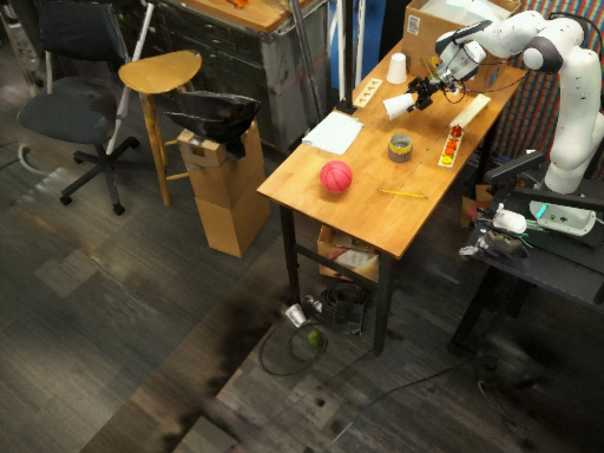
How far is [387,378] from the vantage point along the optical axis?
248.6 centimetres

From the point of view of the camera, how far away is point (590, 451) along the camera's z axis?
2.234 meters

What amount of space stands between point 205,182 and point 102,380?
1026mm

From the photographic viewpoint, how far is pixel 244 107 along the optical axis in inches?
92.82

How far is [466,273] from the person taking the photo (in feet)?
9.243

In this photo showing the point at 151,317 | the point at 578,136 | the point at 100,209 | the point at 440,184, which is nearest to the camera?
the point at 578,136

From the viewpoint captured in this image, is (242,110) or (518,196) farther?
(242,110)

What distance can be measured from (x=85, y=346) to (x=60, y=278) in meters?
0.465

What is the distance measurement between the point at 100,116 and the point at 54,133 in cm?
24.4

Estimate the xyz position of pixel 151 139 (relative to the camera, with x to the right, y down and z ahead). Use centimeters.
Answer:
(-79.1, -45.6, 294.9)

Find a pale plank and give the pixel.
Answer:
(473,111)

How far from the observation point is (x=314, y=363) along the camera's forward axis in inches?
100.49

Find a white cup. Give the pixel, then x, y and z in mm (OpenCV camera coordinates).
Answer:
(399,104), at (379, -476, 2185)

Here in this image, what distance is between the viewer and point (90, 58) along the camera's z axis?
114.30 inches

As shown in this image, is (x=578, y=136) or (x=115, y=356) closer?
(x=578, y=136)

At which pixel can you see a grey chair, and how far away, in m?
(53, 115), 2.962 m

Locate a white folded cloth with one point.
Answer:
(342, 133)

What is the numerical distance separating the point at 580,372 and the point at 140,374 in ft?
6.439

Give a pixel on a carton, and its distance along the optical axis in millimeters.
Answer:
(220, 220), 2781 millimeters

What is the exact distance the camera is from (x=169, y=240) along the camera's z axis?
10.120ft

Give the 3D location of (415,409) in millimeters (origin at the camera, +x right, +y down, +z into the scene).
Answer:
(485, 781, 2386)

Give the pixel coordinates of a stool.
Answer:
(163, 74)

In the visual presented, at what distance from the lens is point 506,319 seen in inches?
103.80
